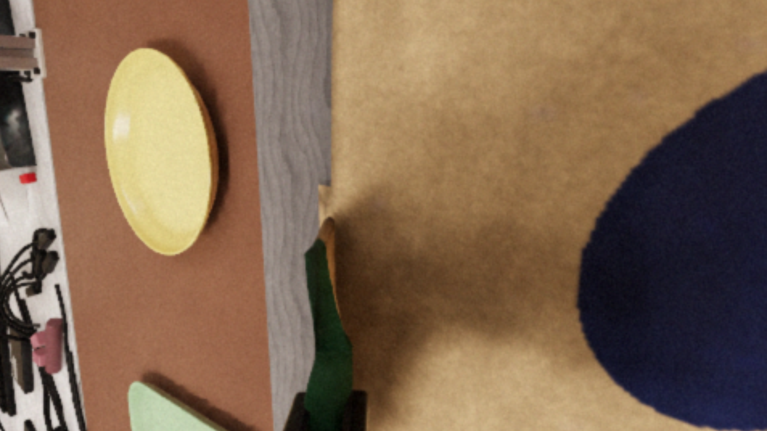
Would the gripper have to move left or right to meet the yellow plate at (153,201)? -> Left
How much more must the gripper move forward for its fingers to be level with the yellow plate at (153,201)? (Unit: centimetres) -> 36.8 centimetres
